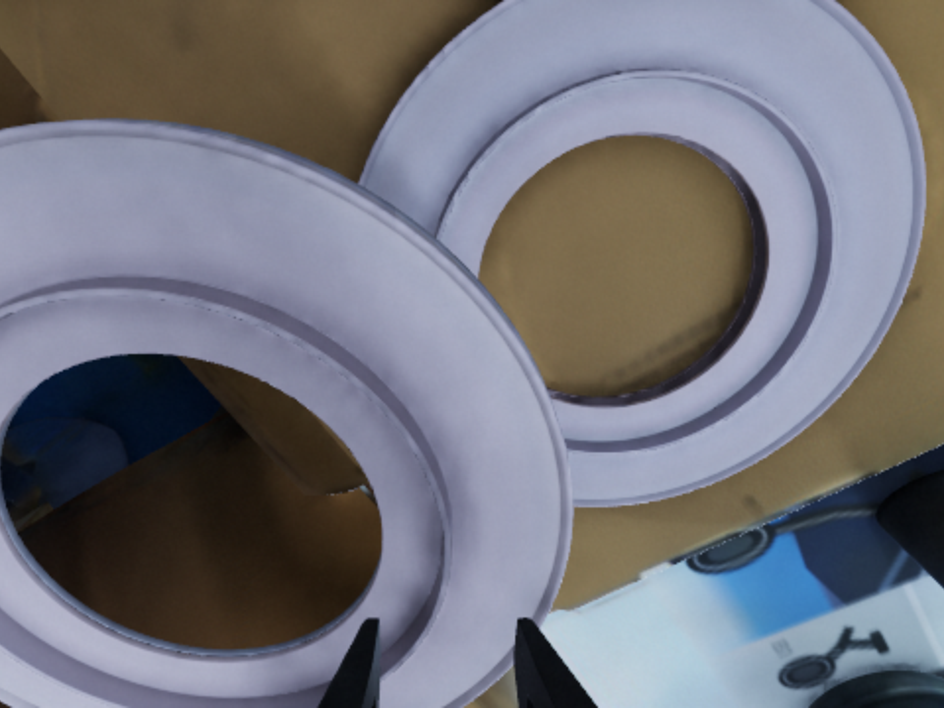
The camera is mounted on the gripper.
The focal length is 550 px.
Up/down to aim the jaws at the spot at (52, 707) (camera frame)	down
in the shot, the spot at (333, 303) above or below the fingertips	above
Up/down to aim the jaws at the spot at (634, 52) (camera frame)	up
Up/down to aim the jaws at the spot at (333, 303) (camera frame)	up
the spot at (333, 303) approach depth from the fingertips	0.02 meters
